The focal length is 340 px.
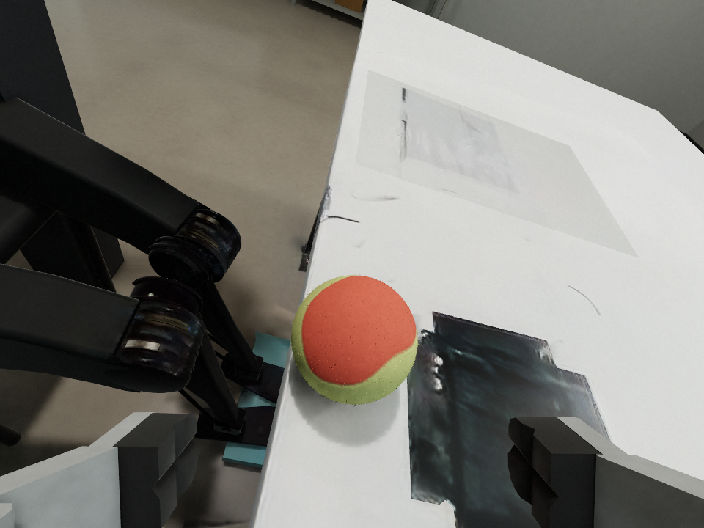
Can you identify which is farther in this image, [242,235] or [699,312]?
[242,235]

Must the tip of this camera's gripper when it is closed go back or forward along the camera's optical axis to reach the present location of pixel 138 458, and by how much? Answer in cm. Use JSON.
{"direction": "back", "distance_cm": 2.0}

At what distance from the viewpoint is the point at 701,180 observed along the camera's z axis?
2.238ft

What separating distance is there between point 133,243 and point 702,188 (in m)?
1.016

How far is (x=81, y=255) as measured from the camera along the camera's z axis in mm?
763

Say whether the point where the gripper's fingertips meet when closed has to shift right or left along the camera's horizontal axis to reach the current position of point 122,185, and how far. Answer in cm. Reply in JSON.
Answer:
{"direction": "left", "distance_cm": 34.4}

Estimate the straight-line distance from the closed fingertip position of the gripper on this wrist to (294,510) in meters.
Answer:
0.100

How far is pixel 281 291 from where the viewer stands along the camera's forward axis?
110.8 cm

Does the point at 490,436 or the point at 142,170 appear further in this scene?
the point at 142,170

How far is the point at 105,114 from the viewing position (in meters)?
1.331

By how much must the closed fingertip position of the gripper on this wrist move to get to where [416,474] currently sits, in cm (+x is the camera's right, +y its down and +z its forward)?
(3.4, 6.7, 9.6)

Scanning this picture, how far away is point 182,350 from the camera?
0.398 meters

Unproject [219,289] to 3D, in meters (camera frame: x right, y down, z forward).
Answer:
(-0.421, 0.080, 1.037)

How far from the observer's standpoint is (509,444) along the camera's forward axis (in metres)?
0.211

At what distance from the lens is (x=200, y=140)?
1426 millimetres

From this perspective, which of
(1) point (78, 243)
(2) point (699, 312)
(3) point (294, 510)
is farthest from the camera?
(1) point (78, 243)

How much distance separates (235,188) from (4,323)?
105.9 cm

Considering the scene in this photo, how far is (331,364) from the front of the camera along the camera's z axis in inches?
5.90

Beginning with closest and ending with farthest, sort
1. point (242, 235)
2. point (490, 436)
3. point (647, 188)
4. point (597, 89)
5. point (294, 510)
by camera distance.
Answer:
1. point (294, 510)
2. point (490, 436)
3. point (647, 188)
4. point (597, 89)
5. point (242, 235)

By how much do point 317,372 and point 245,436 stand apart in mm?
734

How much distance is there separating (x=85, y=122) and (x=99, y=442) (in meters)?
1.671

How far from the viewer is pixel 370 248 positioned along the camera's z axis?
0.274 m

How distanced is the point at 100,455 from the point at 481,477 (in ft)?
0.641

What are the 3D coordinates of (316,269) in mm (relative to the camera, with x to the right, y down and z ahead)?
(-27, 4, 243)

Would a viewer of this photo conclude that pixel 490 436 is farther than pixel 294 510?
Yes

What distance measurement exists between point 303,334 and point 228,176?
134.4cm

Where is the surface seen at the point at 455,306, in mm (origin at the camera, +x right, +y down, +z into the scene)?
(78, 33, 266)
